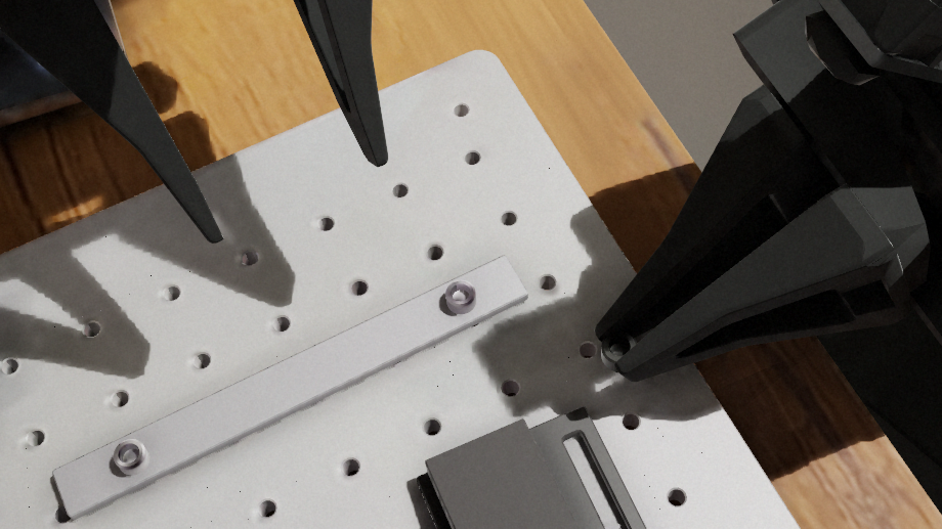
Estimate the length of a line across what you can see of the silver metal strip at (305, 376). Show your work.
Real size: about 14.2 cm
Edges: (60, 496), (517, 274)
Apparent size = sqrt((517 - 60)^2 + (496 - 274)^2) = 508 px
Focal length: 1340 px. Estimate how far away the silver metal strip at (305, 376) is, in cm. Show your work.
Distance = focal length * real size / apparent size = 1340 * 14.2 / 508 = 37.5 cm
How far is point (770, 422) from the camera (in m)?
0.393
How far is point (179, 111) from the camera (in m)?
0.450
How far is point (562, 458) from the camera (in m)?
0.369
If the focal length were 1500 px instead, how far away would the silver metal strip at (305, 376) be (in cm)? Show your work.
Distance = focal length * real size / apparent size = 1500 * 14.2 / 508 = 41.9 cm
